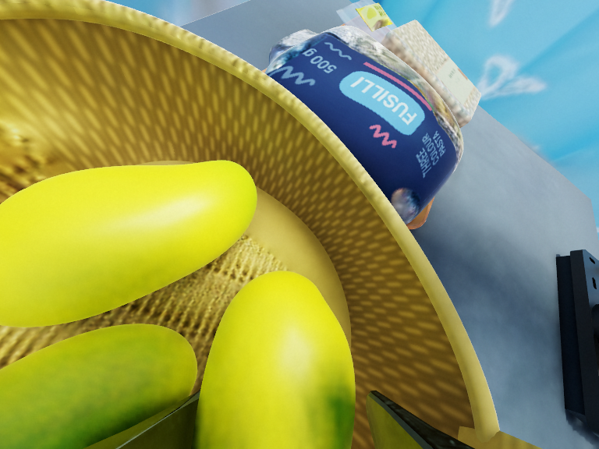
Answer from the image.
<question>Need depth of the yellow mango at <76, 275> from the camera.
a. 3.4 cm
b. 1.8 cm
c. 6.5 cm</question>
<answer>c. 6.5 cm</answer>
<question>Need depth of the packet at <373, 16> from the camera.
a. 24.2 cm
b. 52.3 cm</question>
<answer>a. 24.2 cm</answer>
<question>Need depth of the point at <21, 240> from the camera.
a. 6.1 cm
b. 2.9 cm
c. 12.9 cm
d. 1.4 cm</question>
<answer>a. 6.1 cm</answer>
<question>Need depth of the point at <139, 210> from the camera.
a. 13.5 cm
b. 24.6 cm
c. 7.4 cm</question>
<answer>c. 7.4 cm</answer>
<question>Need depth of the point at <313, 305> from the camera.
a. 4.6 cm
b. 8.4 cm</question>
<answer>b. 8.4 cm</answer>
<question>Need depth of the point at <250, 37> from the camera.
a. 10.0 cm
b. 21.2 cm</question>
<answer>b. 21.2 cm</answer>
